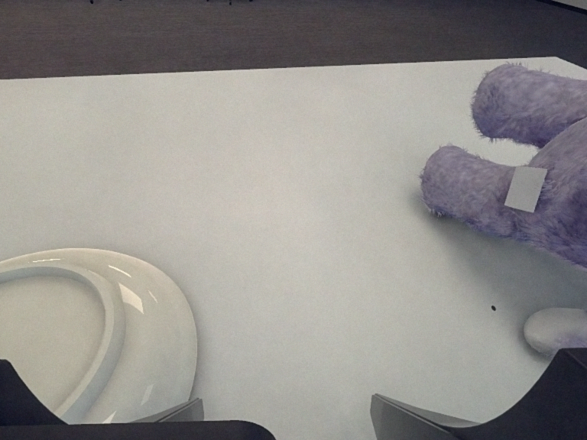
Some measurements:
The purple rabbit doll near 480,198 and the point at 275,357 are 7 in apart.
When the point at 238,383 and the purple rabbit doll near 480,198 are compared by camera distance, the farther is the purple rabbit doll near 480,198.
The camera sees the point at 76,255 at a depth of 9 in.
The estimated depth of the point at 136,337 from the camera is 7 in.
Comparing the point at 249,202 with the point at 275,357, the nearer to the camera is the point at 275,357.
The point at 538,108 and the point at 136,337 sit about 11 in from each other.
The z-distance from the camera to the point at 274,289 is 9 in.
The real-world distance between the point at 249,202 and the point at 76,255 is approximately 5 in.
